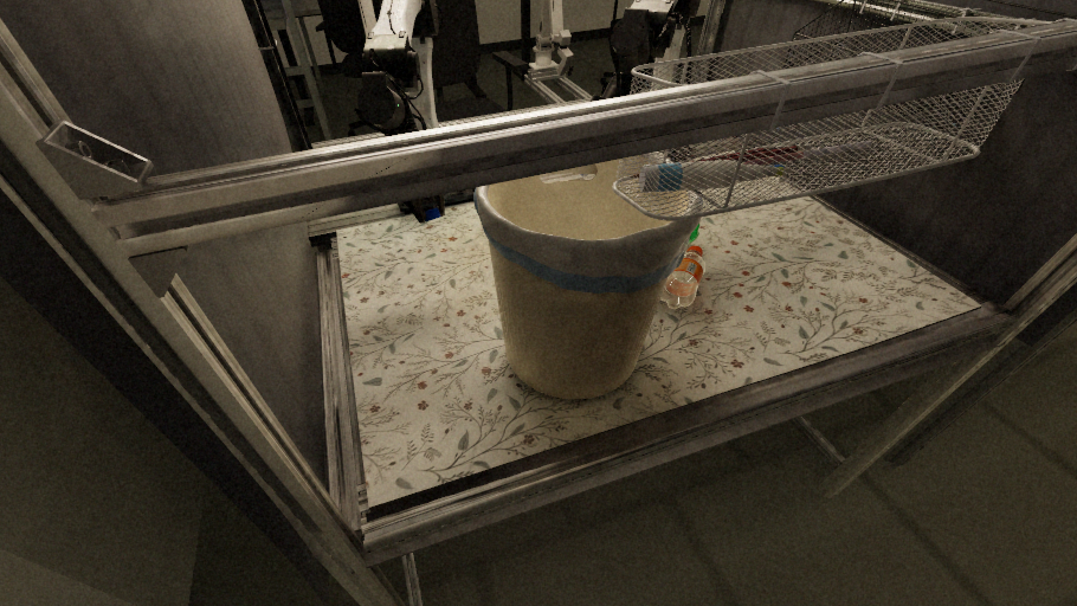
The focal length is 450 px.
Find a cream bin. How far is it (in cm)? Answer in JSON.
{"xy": [580, 326], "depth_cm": 56.8}
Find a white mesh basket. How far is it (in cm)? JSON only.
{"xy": [956, 139], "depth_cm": 44.7}
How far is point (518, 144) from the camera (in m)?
0.28
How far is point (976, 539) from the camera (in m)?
1.26
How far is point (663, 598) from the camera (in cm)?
118.1
